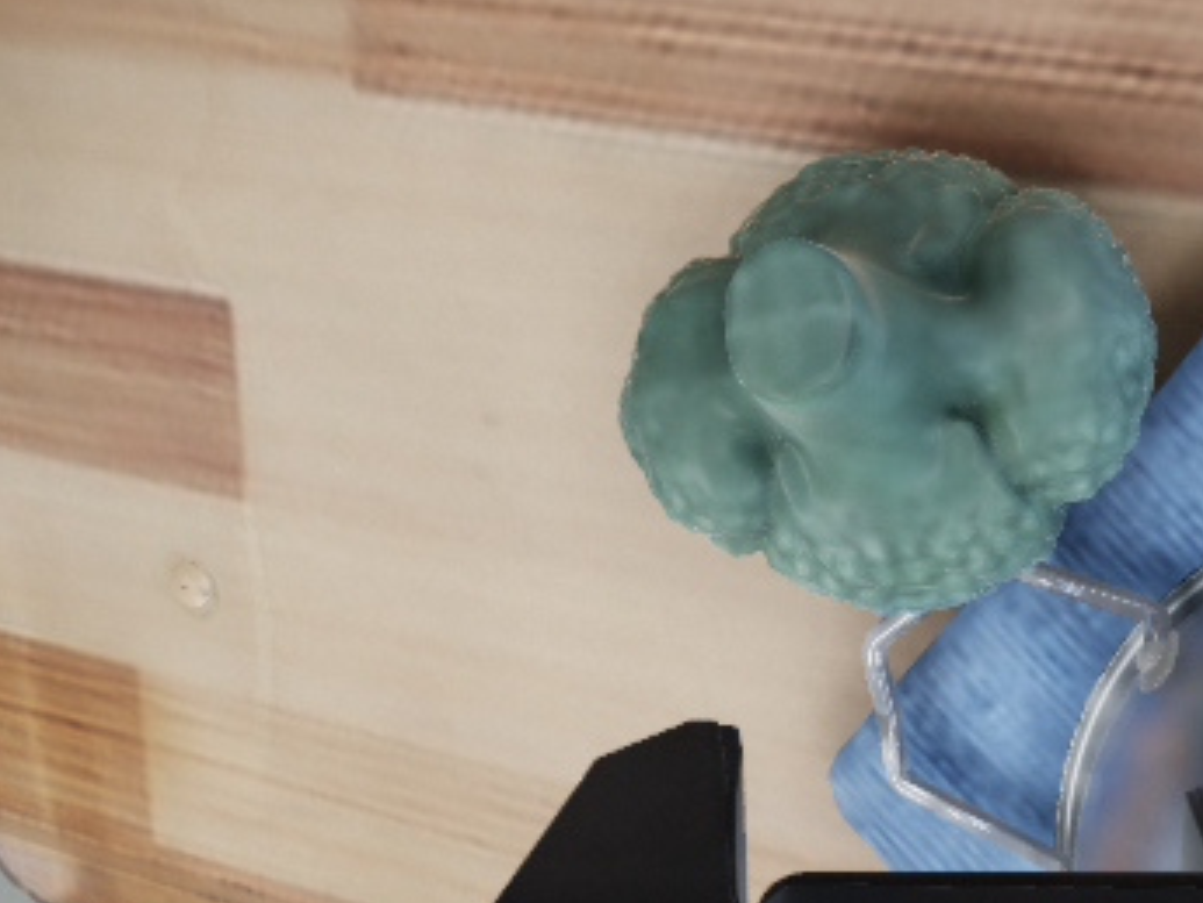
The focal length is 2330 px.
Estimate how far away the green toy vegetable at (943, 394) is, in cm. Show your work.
True size: about 5.2 cm
Edges: (663, 289), (1122, 461)
Size in pixels = sqrt((1122 - 663)^2 + (461 - 289)^2) = 490 px
Distance = focal length * true size / size in pixels = 2330 * 5.2 / 490 = 24.7 cm
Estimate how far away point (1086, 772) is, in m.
0.27
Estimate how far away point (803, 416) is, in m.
0.22
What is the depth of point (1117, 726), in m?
0.25
